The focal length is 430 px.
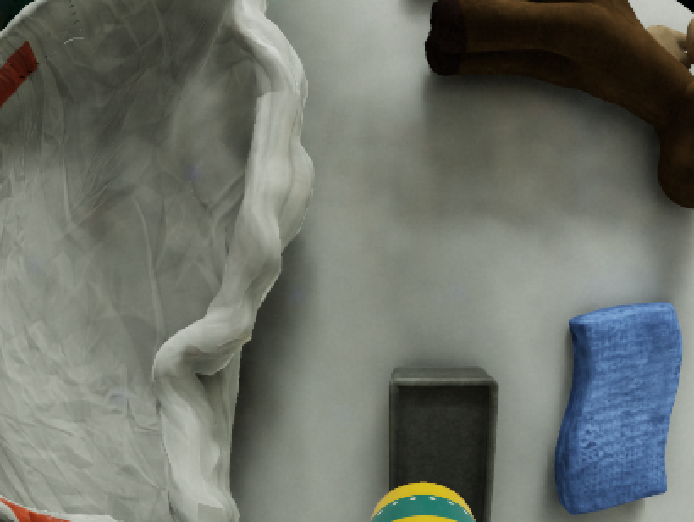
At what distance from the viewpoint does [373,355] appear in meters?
0.211

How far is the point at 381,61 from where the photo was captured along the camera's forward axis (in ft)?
0.726

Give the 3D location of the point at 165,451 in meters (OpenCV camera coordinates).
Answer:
(-0.085, 0.083, 0.168)

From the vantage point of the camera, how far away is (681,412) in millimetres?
182

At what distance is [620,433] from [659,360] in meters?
0.043

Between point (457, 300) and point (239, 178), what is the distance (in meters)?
0.123

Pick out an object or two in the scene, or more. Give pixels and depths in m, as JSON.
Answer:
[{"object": "brown plush toy", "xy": [632, 73], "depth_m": 0.159}]

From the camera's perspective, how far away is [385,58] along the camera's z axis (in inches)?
8.71

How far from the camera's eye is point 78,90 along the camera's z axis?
0.251m

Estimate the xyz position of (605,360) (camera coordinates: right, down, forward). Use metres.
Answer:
(0.124, 0.047, 0.175)

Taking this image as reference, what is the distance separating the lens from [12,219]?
0.831ft

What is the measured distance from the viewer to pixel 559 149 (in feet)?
0.669

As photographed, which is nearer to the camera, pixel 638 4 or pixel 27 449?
pixel 638 4

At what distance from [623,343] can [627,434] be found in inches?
1.93

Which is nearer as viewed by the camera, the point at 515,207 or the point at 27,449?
the point at 515,207

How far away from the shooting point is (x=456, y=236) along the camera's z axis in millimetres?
209

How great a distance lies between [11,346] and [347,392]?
0.844 feet

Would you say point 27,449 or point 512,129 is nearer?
point 512,129
